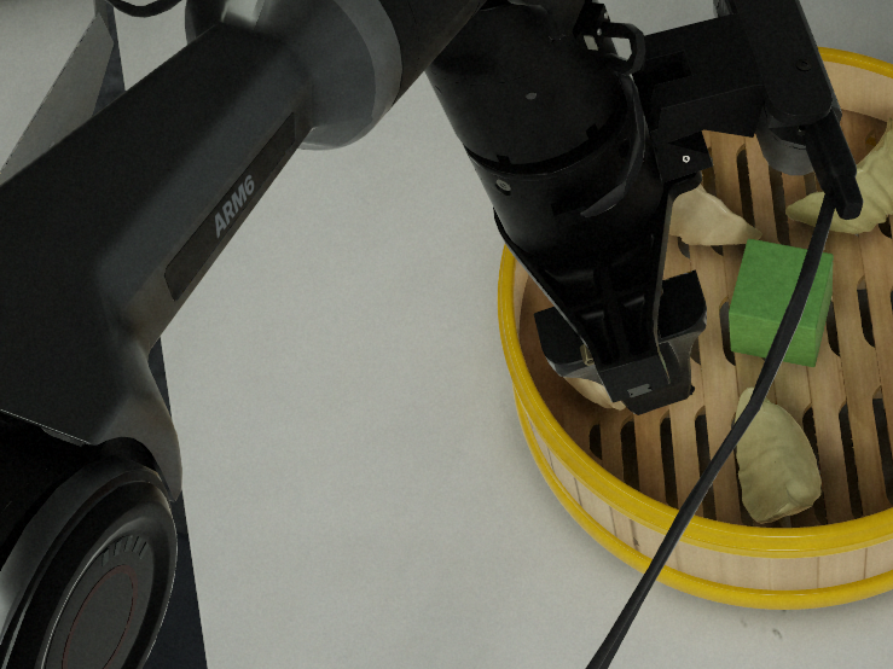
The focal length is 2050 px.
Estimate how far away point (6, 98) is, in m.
0.950
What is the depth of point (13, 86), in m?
0.954
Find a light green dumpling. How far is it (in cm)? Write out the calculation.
Position in the image: (775, 434)
Edge pixels: (739, 469), (810, 445)
Size in pixels = √((810 - 739)² + (469 - 445)²) = 75 px
True size ≈ 2.9 cm
Depth = focal length × true size / size in pixels = 2050 × 2.9 / 75 = 79.3 cm
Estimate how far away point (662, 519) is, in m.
0.738
